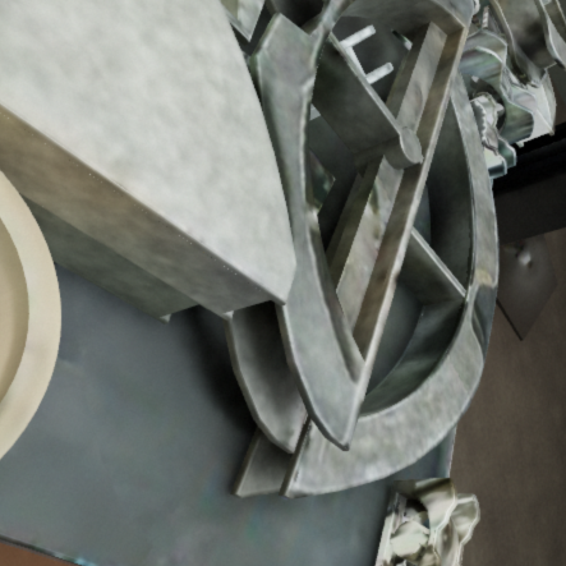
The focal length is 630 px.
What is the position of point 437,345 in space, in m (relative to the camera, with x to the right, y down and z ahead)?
(0.082, 0.033, 0.313)

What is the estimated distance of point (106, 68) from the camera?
0.560ft

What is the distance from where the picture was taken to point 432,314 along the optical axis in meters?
0.339

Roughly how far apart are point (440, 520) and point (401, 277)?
0.426 feet

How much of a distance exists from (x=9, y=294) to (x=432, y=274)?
22.1cm

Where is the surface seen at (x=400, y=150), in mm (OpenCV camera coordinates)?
(53, -57, 272)

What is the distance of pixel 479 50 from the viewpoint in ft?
1.301

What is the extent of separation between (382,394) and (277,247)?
0.122 metres

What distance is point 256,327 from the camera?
0.734 feet

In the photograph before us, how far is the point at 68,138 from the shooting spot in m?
0.158

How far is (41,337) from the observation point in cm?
15.2

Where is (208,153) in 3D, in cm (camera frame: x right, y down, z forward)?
(-1.9, -3.6, 18.8)

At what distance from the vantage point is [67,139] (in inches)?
6.21

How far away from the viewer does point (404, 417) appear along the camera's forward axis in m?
0.267

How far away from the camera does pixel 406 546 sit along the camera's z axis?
27.1 cm
